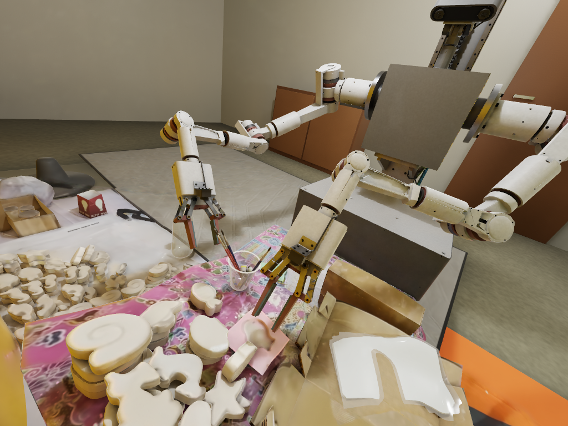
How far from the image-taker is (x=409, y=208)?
2.980 feet

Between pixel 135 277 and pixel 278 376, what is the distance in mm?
755

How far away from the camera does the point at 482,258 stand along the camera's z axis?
4.657 ft

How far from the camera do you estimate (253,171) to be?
2.039 m

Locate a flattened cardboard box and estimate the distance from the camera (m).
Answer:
(313, 405), 0.324 m

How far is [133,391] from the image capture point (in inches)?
9.29

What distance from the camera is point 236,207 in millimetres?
1401

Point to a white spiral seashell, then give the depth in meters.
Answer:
[121, 338], 0.277 meters

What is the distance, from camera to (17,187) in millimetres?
987

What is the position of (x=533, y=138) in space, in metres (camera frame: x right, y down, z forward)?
(0.697, -0.207, 0.598)

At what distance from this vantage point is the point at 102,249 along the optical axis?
36.06 inches

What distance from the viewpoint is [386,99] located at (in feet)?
2.398

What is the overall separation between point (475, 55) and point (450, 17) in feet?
0.775

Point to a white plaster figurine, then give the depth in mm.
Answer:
(208, 331), 335 mm

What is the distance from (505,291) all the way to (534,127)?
1025 millimetres

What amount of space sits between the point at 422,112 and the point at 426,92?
0.056m

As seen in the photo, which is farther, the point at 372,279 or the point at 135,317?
the point at 372,279

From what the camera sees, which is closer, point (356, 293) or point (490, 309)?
point (356, 293)

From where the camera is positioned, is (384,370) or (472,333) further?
(472,333)

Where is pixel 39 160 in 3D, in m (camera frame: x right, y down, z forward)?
(-1.327, -0.285, 1.161)
